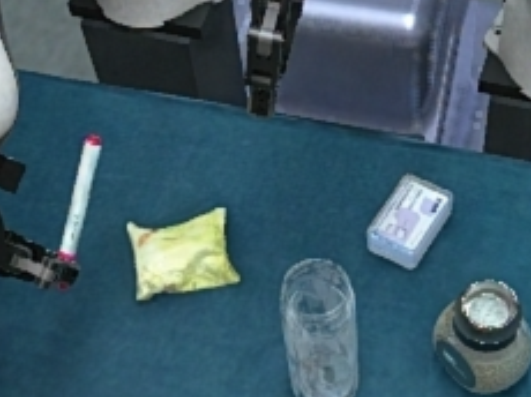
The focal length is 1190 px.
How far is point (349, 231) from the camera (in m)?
1.27
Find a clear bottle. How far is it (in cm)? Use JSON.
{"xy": [324, 301], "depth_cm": 110.4}
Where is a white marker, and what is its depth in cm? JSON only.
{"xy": [68, 238], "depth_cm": 110.2}
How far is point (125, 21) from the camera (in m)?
1.41
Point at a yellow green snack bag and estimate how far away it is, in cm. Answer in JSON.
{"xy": [185, 266], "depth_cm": 124.7}
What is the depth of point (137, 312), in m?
1.25
